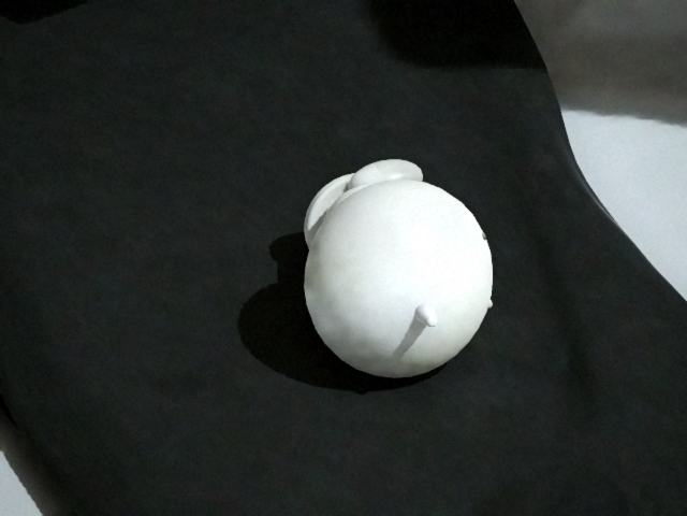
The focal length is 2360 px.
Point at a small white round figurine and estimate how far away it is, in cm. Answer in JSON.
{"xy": [381, 264], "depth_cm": 56.1}
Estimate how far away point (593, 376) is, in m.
0.591
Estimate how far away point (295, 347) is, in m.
0.597
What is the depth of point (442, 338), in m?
0.570
